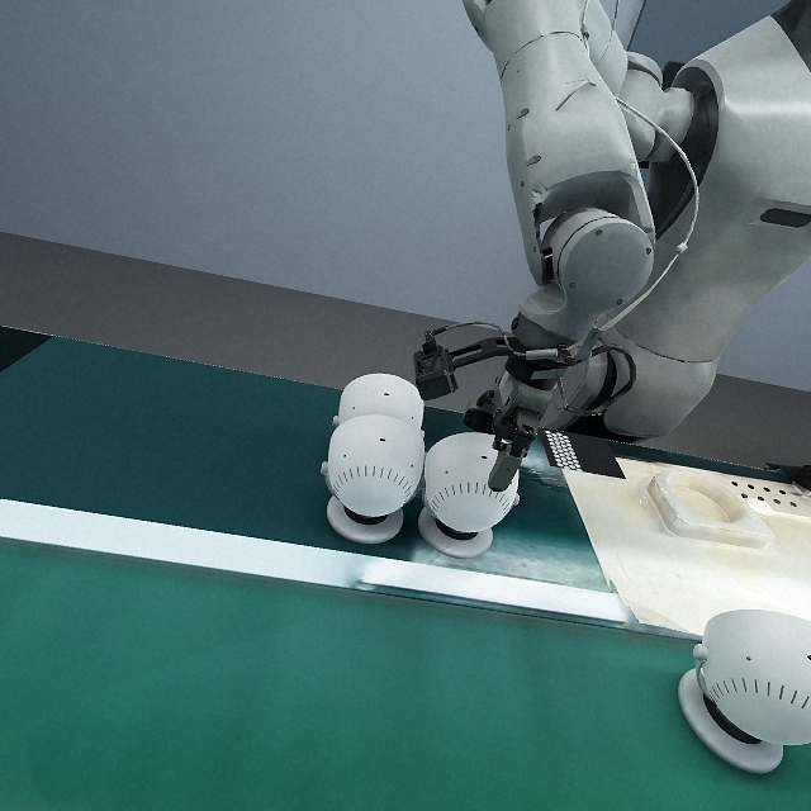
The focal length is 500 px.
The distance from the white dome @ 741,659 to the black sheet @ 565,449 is 438 millimeters.
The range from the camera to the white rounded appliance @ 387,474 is 553 millimeters.
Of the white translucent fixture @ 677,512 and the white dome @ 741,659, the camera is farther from the white translucent fixture.
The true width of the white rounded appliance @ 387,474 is 116 millimeters.
